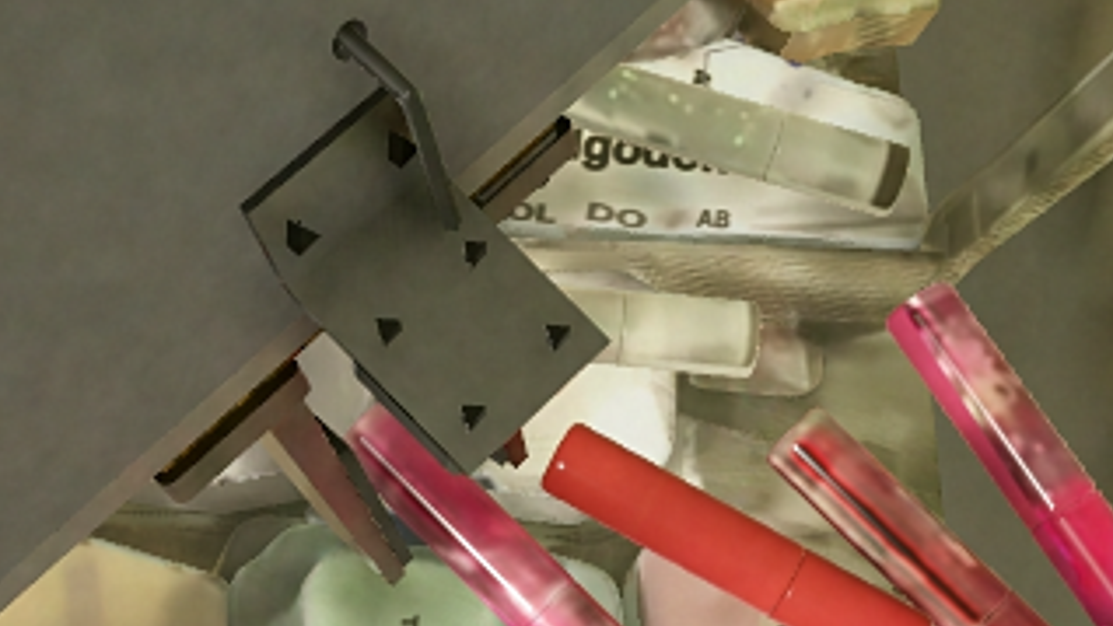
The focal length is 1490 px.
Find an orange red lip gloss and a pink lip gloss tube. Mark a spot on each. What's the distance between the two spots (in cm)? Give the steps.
Orange red lip gloss: at (747, 547), depth ≈ 30.9 cm
Pink lip gloss tube: at (950, 326), depth ≈ 32.5 cm
Gap in the image plane ≈ 6.6 cm
Depth gap = 32.5 - 30.9 = 1.6 cm
Distance = √(gap in the image plane² + depth gap²) = √(6.6² + 1.6²) = 6.8 cm
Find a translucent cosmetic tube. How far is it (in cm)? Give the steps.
Location: (719, 113)
Edge pixels: (663, 153), (684, 81)
Size in pixels = √((684 - 663)² + (153 - 81)²) = 75 px
Real size ≈ 1.7 cm
Depth = focal length × real size / size in pixels = 1490 × 1.7 / 75 = 33.8 cm
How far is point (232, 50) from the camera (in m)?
0.169
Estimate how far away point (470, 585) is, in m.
0.310
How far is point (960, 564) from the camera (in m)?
0.310
